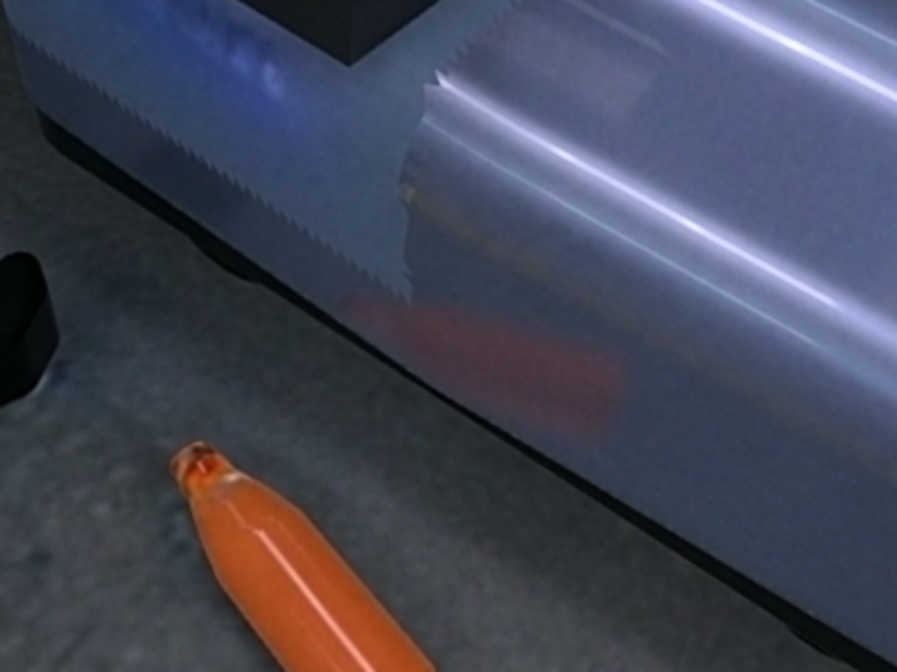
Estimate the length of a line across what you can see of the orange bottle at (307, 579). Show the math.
Physical size ≈ 5.9 cm
Opposite edges: (250, 623), (339, 556)
Apparent size = √((339 - 250)² + (623 - 556)²) = 111 px
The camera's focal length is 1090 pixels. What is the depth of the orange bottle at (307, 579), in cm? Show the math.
Depth = focal length × physical size / apparent size = 1090 × 5.9 / 111 = 57.9 cm
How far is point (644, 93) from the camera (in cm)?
50.7
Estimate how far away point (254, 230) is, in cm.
60.1
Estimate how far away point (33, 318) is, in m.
0.656
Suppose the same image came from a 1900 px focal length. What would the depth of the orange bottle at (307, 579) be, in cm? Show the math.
Depth = focal length × physical size / apparent size = 1900 × 5.9 / 111 = 101.0 cm
